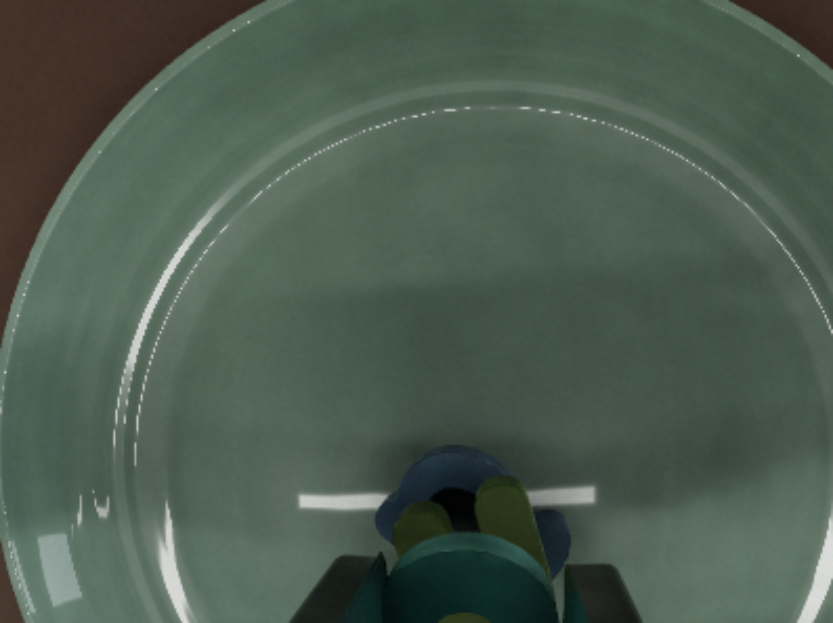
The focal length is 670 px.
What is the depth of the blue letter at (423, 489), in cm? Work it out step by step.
Physical size ~ 2.3 cm
Edge pixels: (375, 518), (486, 453)
Apparent size = sqrt((486 - 375)**2 + (518 - 453)**2) = 129 px
Depth = focal length * physical size / apparent size = 670 * 2.3 / 129 = 11.9 cm
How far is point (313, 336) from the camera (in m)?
0.127
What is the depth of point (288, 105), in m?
0.120
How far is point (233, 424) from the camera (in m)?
0.127
